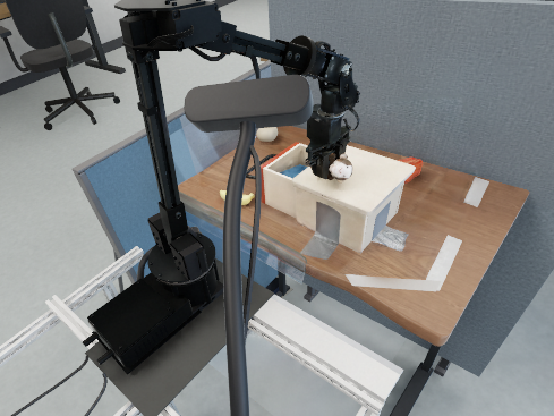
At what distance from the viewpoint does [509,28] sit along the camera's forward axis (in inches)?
27.03

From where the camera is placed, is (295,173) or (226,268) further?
(295,173)

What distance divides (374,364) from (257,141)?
657 mm

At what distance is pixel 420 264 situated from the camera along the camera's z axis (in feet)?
2.129

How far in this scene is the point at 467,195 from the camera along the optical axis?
2.577 feet

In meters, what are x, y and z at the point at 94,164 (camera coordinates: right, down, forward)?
(-0.405, -0.096, 0.805)

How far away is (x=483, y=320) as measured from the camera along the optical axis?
1.016m

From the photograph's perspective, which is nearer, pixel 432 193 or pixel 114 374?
pixel 114 374

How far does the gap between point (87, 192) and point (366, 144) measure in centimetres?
65.5

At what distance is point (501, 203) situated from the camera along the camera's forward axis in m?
0.763

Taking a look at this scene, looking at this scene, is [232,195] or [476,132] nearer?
[232,195]

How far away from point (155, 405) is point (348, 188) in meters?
0.437

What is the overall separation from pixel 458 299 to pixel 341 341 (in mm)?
202

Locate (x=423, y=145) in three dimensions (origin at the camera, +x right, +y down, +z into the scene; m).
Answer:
(0.304, -0.128, 0.870)

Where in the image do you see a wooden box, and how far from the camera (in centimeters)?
[360, 194], 63.5 centimeters

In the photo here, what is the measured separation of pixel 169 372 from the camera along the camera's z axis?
18.59 inches

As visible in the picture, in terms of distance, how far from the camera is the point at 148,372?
47.2 cm

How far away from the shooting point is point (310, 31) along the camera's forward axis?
0.884 meters
